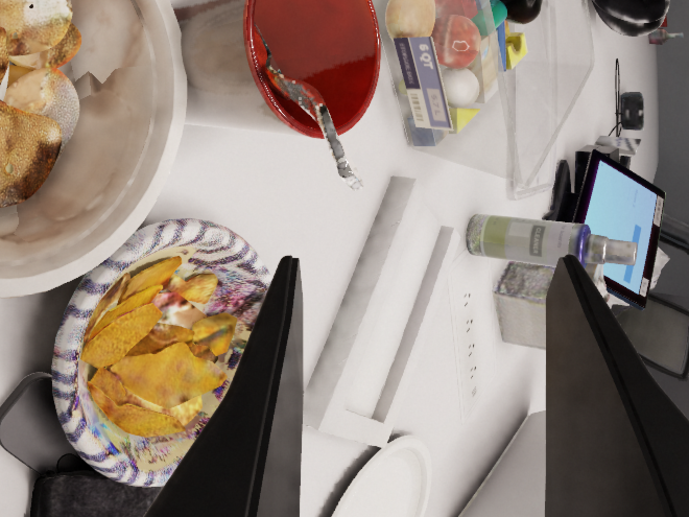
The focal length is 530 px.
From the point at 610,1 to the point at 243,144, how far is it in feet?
3.121

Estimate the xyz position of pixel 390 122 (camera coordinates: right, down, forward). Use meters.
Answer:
(0.040, -0.118, 0.452)

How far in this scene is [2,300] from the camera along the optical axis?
0.717ft

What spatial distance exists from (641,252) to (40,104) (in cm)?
89.0

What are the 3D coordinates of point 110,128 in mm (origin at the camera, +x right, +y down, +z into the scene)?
(-109, -58, 225)

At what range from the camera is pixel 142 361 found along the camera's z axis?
275 millimetres

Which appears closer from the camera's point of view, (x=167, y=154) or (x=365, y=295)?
(x=167, y=154)

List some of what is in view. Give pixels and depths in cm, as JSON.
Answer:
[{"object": "brown snack", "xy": [20, 146], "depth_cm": 20.0}, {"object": "white rectangular tray", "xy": [410, 240], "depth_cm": 48.5}]

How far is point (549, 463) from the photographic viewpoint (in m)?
0.091

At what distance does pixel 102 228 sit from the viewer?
20.3 centimetres

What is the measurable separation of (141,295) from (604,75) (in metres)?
1.298

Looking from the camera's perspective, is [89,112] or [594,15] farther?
[594,15]

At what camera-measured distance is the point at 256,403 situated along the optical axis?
2.63 inches

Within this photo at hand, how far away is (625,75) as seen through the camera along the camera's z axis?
58.37 inches

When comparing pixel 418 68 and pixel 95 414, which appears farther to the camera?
pixel 418 68

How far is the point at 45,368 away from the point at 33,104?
0.131m

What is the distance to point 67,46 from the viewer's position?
212 mm

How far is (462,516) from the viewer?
737mm
